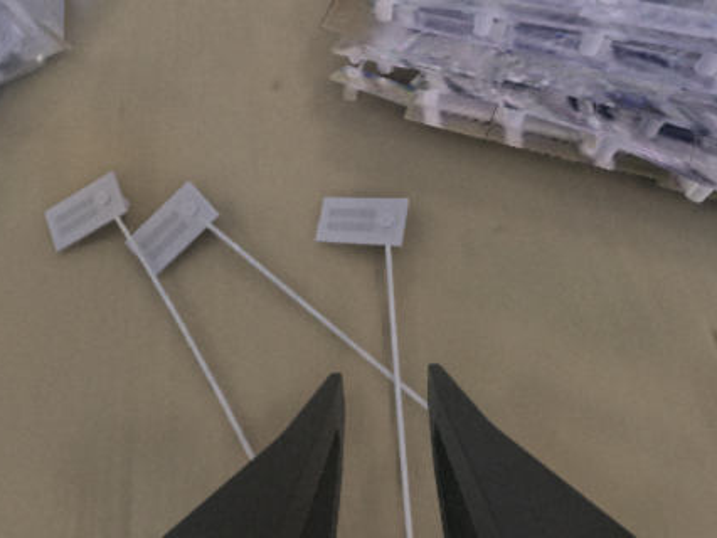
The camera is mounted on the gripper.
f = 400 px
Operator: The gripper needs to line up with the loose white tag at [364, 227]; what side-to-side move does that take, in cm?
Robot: Left 0.8 centimeters
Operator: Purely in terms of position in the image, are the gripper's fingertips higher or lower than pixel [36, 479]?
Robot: Higher
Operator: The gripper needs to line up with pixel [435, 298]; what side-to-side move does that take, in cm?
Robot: Right 2.1 centimeters
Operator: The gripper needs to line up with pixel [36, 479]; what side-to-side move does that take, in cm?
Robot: Left 12.5 centimeters
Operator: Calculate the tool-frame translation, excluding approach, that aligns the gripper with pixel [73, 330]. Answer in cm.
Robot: Left 12.8 centimeters and down 1.8 centimeters
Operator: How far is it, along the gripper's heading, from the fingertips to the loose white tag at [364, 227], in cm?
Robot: 7.1 centimeters
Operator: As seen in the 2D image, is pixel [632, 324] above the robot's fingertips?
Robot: Yes
